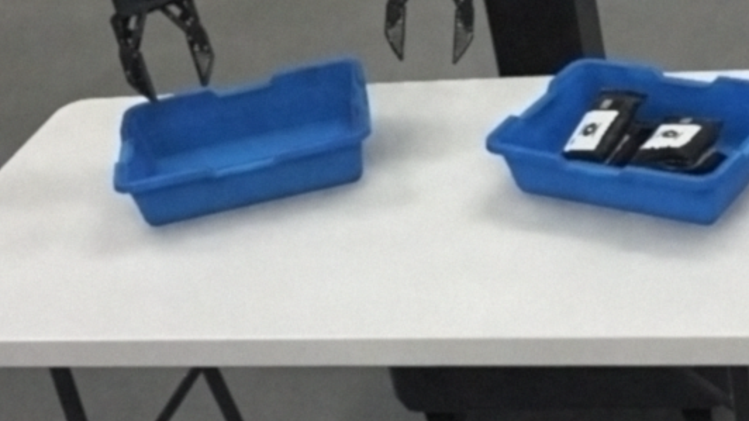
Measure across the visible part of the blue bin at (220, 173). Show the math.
Real span ~ 32.0 cm
Opposite edges: (114, 172), (369, 114)
Span in the image = sqrt((369 - 114)**2 + (172 - 114)**2) = 262 px
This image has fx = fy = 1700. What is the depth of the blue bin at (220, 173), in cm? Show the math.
Depth = focal length * real span / span in the image = 1700 * 32.0 / 262 = 207.6 cm
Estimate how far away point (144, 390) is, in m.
3.171
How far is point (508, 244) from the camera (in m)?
1.968
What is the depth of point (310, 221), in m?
2.079
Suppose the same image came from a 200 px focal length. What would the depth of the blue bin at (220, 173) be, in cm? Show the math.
Depth = focal length * real span / span in the image = 200 * 32.0 / 262 = 24.4 cm
